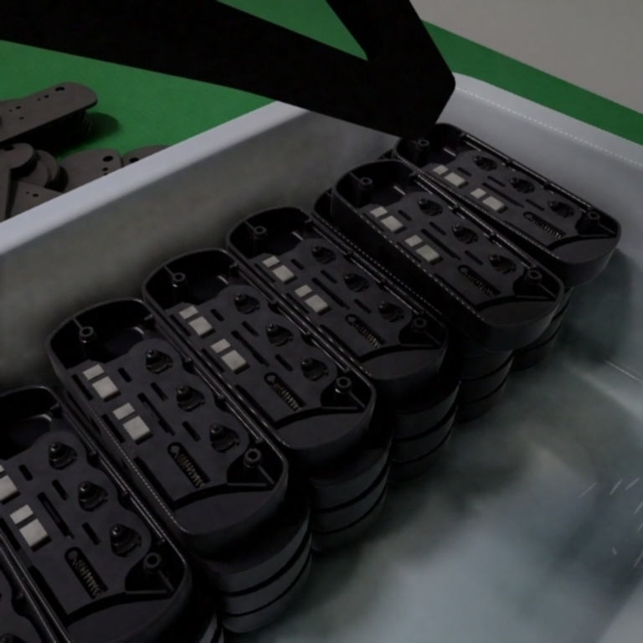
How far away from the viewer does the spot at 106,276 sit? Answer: Approximately 0.235m
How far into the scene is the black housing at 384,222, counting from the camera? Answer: Approximately 0.236m
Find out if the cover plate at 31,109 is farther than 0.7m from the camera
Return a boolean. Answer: False
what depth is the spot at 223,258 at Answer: Approximately 0.242m
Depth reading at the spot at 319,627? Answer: Approximately 0.209m
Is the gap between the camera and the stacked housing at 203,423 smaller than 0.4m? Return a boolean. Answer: True
